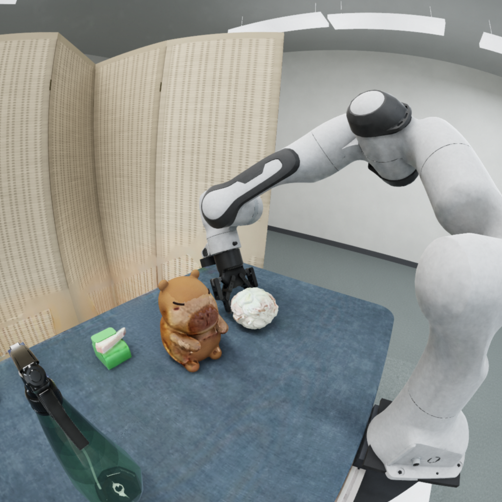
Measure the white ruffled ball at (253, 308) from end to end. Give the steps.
Real span ~ 11.9 cm
Opposite edges: (233, 318), (274, 298)
Span in pixels = sqrt((274 - 233)**2 + (318 - 298)**2) = 46 px
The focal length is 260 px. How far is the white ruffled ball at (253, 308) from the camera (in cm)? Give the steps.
Depth = focal length * real span / span in pixels = 260 * 11.9 / 46 = 67.3 cm
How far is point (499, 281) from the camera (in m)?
0.16
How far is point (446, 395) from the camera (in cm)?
22.8
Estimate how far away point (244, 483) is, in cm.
27.4
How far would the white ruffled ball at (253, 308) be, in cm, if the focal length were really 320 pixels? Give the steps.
Depth = focal length * real span / span in pixels = 320 * 11.9 / 46 = 82.8 cm
